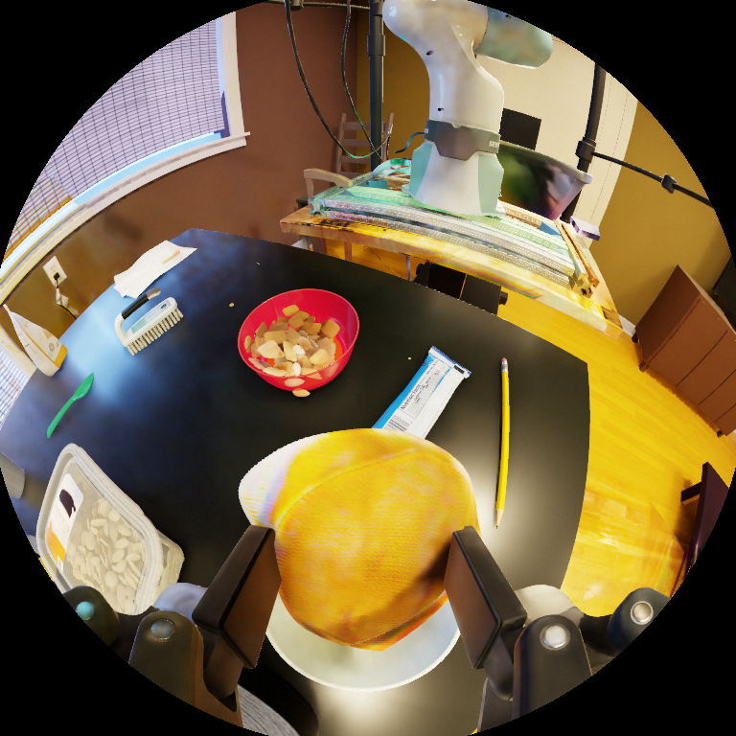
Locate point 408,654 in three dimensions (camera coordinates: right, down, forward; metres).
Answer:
(0.025, 0.174, 0.089)

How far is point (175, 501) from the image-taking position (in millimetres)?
176

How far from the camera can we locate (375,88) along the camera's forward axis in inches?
15.33

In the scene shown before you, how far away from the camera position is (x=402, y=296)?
34.5 centimetres

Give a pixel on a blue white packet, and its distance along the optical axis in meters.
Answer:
(416, 409), 0.227 meters

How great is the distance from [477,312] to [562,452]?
8.25 inches

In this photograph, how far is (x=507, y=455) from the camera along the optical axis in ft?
0.68

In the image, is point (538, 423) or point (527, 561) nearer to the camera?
point (527, 561)

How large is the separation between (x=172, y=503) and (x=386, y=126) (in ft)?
6.19

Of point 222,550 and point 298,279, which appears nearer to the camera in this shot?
point 222,550

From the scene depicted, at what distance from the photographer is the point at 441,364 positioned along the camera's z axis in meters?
0.26

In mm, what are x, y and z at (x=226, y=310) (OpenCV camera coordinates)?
(-200, -82, 329)

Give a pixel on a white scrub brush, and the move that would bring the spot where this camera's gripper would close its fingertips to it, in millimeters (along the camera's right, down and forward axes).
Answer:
[154, 319], offset (-299, -123, 216)

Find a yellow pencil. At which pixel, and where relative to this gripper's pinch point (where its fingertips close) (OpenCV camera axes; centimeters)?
(504,438), offset (13.0, 1.2, 15.3)

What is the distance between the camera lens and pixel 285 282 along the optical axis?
1.197ft

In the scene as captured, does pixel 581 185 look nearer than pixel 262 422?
No

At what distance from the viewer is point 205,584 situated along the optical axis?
13.6 cm

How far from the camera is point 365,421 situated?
0.24m

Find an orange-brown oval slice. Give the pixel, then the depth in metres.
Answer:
(365, 544), 0.057 metres

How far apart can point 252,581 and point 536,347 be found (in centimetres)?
36.5

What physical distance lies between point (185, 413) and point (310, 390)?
14.3 centimetres
